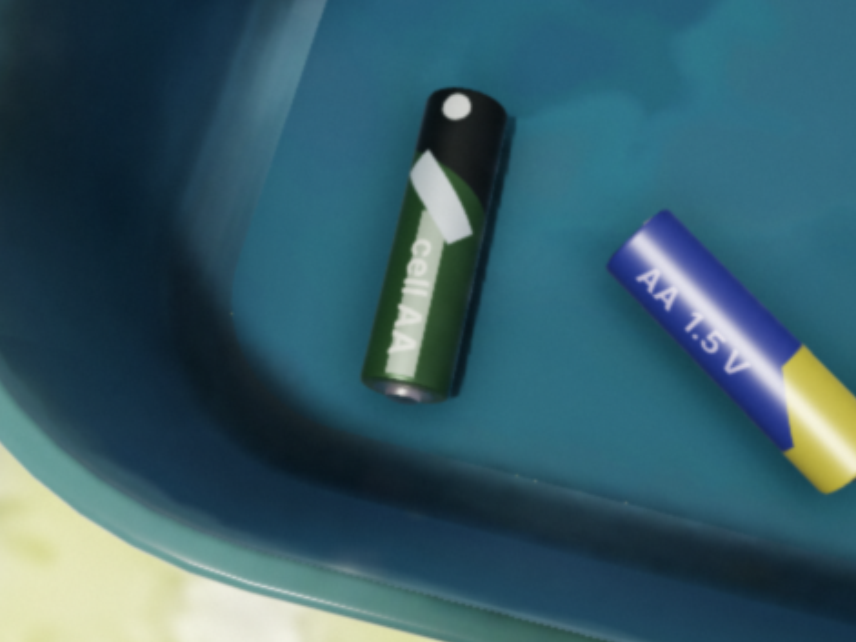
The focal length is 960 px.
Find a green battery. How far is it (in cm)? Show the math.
Pixel: (429, 308)
Edges: (400, 403), (475, 91)
Size in the image = sqrt((475 - 400)^2 + (403 - 91)^2) = 321 px
True size ≈ 5.1 cm
Distance = focal length * true size / size in the image = 960 * 5.1 / 321 = 15.3 cm
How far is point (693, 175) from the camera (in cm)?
16.6
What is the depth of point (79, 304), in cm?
12.0
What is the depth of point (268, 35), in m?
0.164
